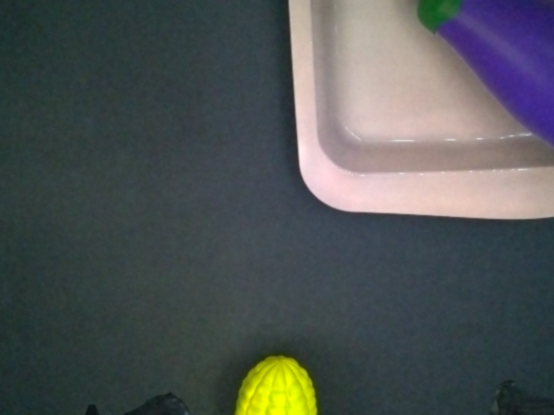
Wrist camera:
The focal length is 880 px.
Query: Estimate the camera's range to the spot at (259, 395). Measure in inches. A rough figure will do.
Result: I'd estimate 11 inches.
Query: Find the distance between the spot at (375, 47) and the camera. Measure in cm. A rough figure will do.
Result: 26 centimetres, roughly.
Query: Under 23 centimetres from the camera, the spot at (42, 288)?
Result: Nope
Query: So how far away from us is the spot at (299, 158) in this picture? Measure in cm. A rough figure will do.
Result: The depth is 27 centimetres.
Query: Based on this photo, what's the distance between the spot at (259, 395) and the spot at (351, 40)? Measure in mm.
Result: It comes to 117 millimetres.
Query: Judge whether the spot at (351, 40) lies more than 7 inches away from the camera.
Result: Yep
